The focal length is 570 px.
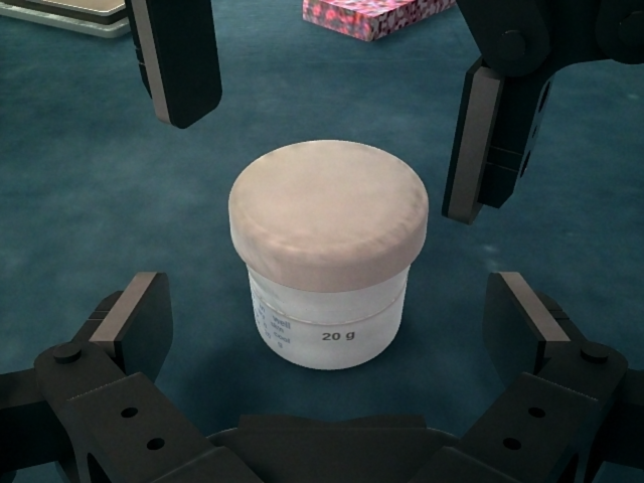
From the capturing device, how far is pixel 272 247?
14.0 cm

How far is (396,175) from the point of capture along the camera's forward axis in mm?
160

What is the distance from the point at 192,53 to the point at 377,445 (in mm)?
117

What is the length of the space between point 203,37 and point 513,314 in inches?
4.33

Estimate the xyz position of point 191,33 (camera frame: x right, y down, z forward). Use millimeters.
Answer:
(-35, -56, 155)

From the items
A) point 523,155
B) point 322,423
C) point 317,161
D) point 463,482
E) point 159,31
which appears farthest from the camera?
point 317,161

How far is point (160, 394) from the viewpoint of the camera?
0.298ft

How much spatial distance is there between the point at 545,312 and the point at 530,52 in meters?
0.06

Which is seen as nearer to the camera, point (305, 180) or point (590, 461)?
point (590, 461)

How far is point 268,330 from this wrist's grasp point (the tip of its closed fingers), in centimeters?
2.3

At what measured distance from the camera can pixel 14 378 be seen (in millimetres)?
112

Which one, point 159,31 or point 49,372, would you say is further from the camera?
point 159,31

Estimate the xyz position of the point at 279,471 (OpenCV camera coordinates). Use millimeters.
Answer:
(-6, 34, 84)

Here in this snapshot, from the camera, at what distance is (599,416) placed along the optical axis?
9.5 centimetres

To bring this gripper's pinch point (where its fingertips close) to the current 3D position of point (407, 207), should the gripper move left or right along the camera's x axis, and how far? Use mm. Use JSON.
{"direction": "right", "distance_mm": 20}

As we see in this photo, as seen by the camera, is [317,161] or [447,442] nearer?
[447,442]

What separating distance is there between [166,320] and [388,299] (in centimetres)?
6.1

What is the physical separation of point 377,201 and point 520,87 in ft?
0.17

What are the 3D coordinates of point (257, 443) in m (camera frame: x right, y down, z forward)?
(-0.010, 0.031, 0.089)

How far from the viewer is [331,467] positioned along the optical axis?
8.4 cm

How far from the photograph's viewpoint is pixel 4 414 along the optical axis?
104 millimetres

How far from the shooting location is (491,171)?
0.12 m

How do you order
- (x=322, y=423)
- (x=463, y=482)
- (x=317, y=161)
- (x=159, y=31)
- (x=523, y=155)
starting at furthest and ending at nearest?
1. (x=317, y=161)
2. (x=159, y=31)
3. (x=523, y=155)
4. (x=322, y=423)
5. (x=463, y=482)

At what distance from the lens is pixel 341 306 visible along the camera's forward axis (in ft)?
0.50

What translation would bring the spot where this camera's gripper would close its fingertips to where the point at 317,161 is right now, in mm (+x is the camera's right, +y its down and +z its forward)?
(-3, -38, 4)

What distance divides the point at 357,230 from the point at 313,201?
1.6 centimetres

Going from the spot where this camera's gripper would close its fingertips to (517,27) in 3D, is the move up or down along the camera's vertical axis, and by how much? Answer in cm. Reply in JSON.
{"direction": "up", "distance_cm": 5.1}
